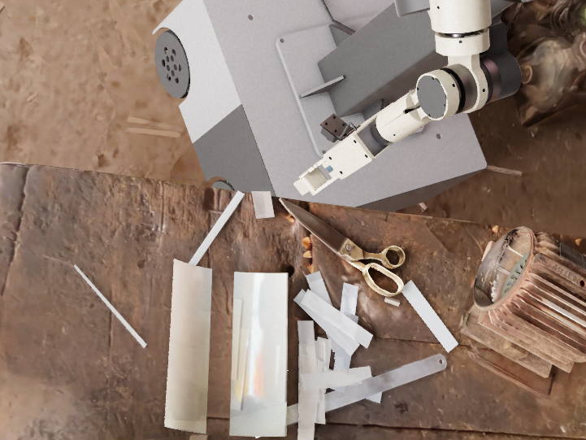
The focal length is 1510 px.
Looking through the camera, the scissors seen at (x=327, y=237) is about 2.2 metres away.
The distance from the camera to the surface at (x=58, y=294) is 2.0 metres.
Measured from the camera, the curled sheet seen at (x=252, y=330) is 2.1 metres away.
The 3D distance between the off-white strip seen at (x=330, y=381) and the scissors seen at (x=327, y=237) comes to 0.2 metres.
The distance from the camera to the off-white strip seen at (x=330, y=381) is 2.1 metres.
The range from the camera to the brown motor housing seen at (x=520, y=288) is 2.1 metres.
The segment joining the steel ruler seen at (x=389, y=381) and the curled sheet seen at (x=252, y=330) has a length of 0.2 metres.
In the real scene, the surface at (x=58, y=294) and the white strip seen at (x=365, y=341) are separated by 0.5 metres, point to point.
